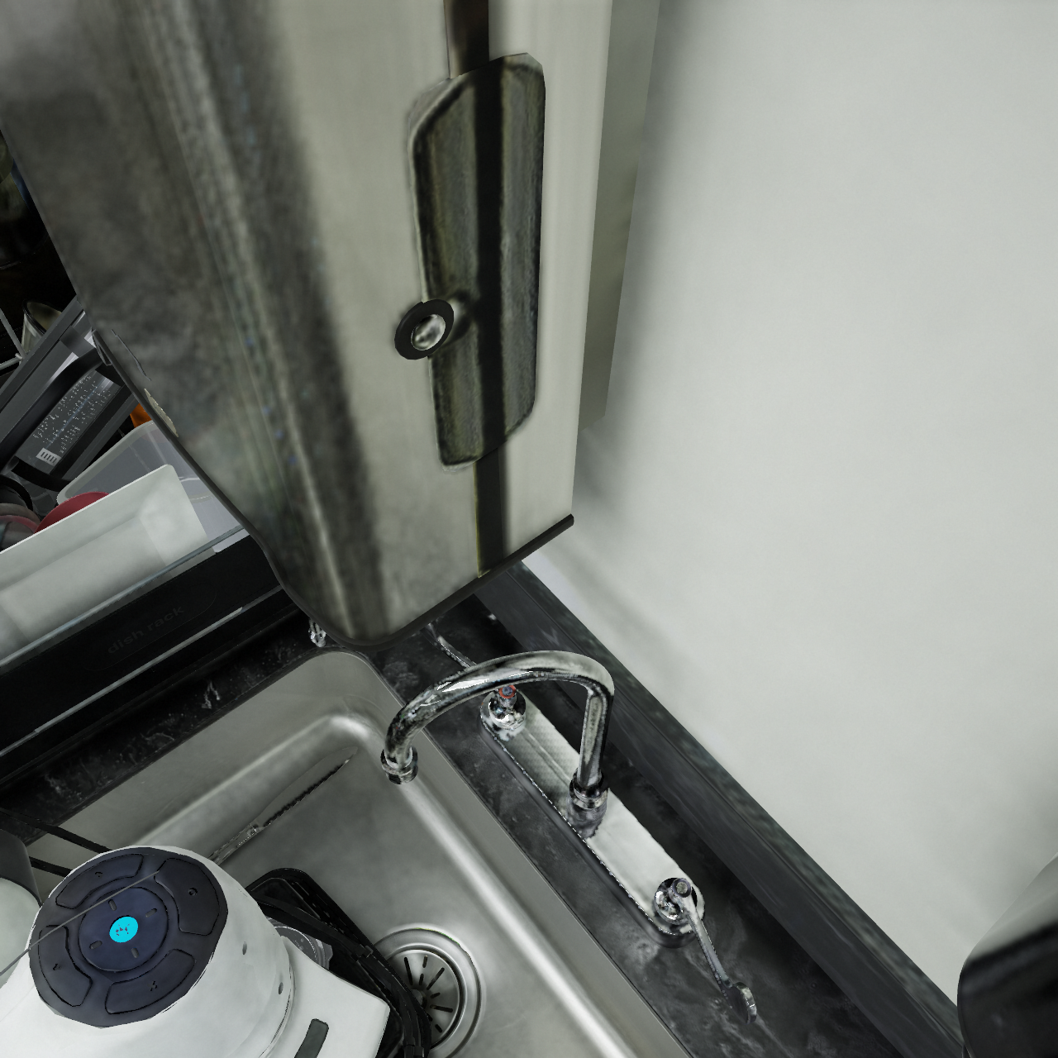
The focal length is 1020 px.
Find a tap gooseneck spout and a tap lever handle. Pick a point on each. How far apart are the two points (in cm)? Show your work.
Tap gooseneck spout: at (399, 769), depth ≈ 62.9 cm
Tap lever handle: at (735, 998), depth ≈ 67.6 cm
Offset in the image plane ≈ 27.2 cm
Depth offset = 67.6 − 62.9 = 4.7 cm
Straight-line distance = √(offset in the image plane² + depth offset²) = √(27.2² + 4.7²) = 27.6 cm
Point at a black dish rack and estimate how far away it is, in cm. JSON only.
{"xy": [172, 619], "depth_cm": 80.8}
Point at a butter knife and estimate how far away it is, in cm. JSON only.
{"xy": [294, 798], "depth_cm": 98.2}
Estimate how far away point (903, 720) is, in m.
0.536
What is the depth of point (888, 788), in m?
0.584
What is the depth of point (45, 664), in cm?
74.9
